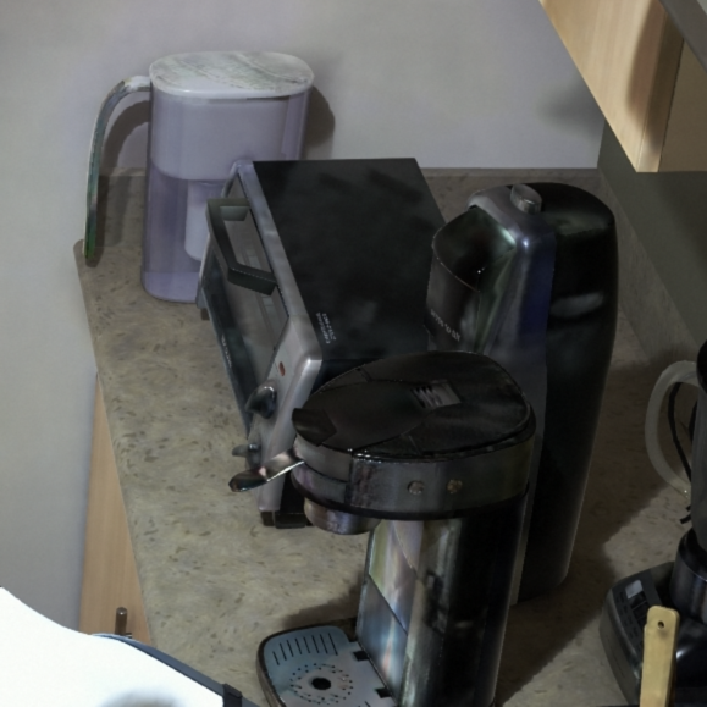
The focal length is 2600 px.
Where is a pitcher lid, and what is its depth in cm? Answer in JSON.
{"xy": [188, 79], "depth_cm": 274.5}
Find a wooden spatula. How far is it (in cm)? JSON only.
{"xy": [657, 695], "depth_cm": 197.2}
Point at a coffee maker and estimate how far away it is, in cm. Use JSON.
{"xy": [412, 442], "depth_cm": 215.1}
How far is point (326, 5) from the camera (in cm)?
287.6
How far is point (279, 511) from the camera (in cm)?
251.5
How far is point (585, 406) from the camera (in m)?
2.400
